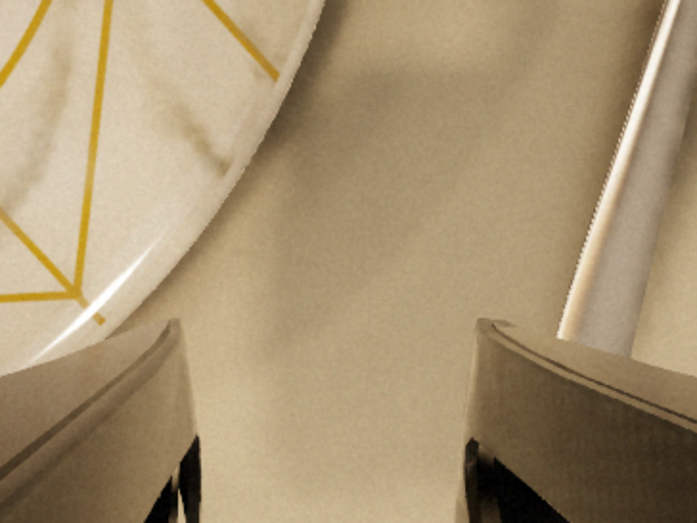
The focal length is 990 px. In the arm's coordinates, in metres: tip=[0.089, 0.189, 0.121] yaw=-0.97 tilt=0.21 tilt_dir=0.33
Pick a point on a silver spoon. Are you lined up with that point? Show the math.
Silver spoon: pixel (667, 75)
Where the gripper would land: (262, 225)
Error right in the picture: about 0.067 m
Error up in the picture: about 0.027 m
Picture right, in the arm's axes = (cos(yaw), sin(yaw)) = (cos(-0.97), sin(-0.97)) = (0.565, -0.825)
Picture up, in the arm's axes = (-sin(yaw), cos(yaw)) = (0.825, 0.565)
Move = error right * picture right + error up * picture up = 0.067 * (0.565, -0.825) + 0.027 * (0.825, 0.565) = (0.060, -0.040) m
New position = tip + move = (0.089, 0.189) + (0.060, -0.040) = (0.149, 0.149) m
Length of the move = sqrt(0.060^2 + (-0.040)^2) = 0.072 m
Lined up (within 0.02 m)? 0.072 >= 0.02, so no
